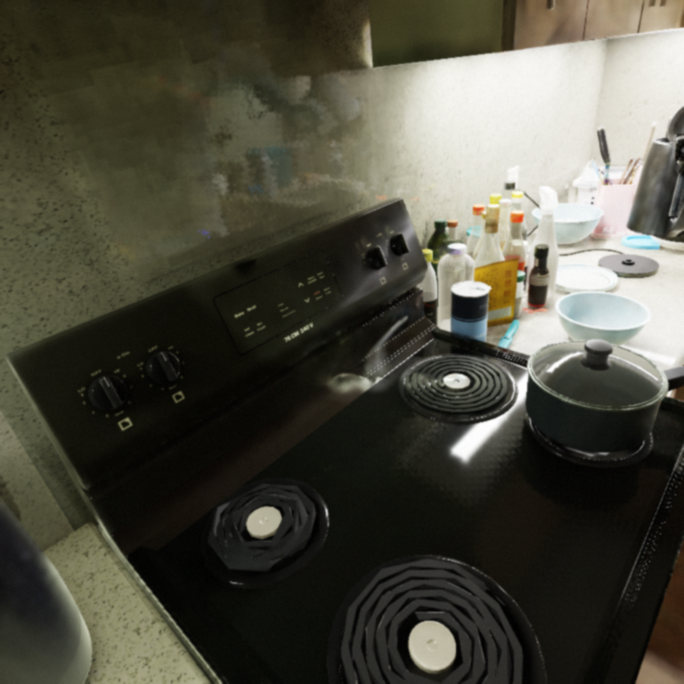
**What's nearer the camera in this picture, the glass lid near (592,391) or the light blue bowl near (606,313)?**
the glass lid

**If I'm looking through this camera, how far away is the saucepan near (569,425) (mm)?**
673 millimeters

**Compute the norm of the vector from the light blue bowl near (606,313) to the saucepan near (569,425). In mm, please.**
522 millimeters

